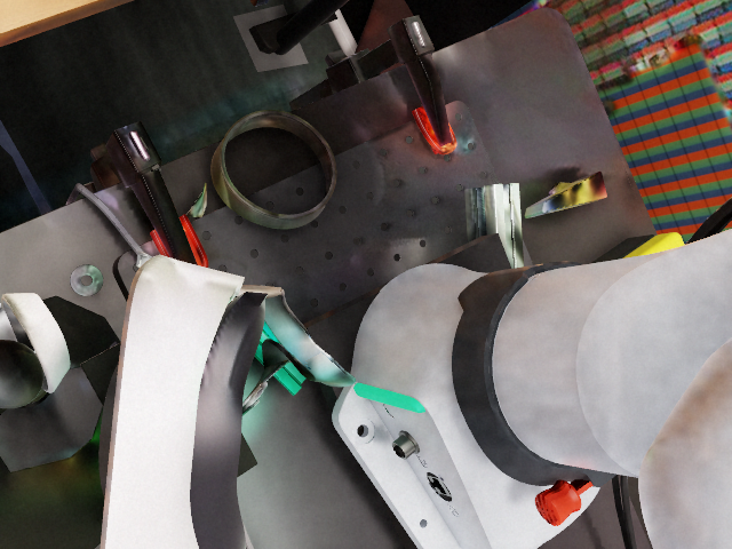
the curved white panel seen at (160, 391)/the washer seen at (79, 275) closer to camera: the curved white panel
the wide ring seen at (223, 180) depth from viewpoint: 54.6 cm
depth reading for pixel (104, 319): 53.3 cm
